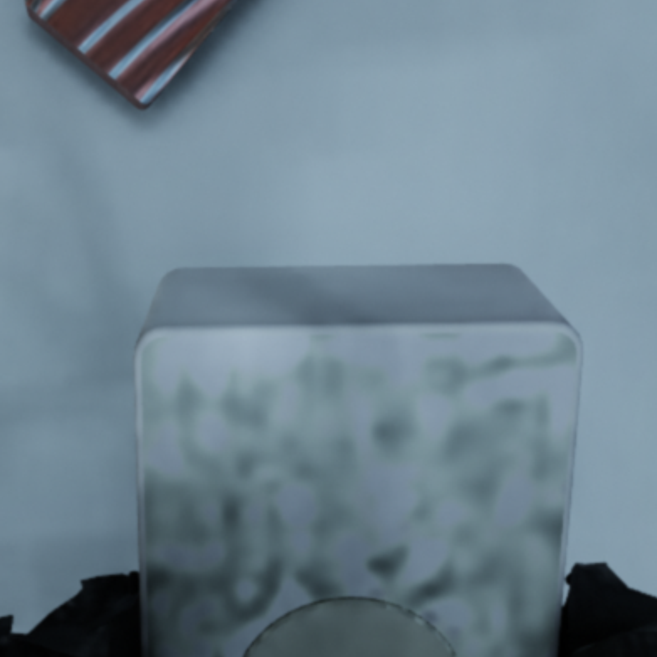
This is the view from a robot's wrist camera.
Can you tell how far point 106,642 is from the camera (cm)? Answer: 8.6 cm
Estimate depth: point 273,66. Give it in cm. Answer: 18.1 cm
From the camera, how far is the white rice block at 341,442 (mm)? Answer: 91 mm
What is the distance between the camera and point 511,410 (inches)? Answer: 3.6 in
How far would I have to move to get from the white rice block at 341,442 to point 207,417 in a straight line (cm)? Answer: 1.1 cm
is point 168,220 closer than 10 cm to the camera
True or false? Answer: False
